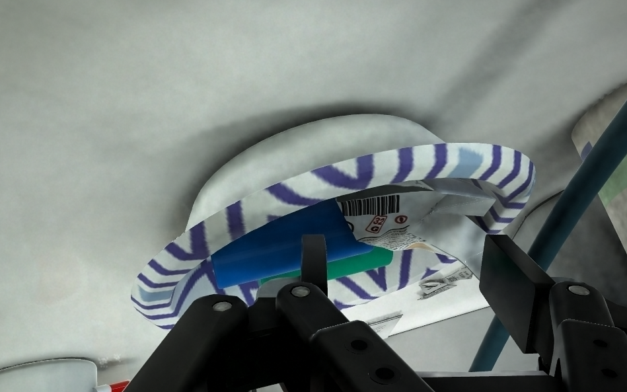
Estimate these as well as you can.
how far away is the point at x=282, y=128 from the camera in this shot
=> I'd say 16.2 centimeters.
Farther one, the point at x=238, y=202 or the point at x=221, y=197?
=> It would be the point at x=221, y=197.
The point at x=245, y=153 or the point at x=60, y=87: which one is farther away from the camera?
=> The point at x=245, y=153, it's more distant.
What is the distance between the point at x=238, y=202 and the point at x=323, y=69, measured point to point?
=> Close to 4.8 centimeters.
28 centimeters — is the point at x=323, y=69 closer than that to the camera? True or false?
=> True
